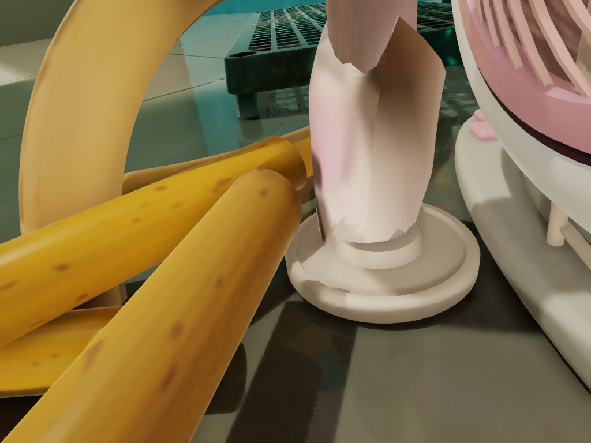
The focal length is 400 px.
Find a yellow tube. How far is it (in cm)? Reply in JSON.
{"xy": [150, 369], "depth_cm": 5.1}
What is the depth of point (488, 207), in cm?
12.6
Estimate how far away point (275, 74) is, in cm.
26.7
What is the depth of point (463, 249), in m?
0.12
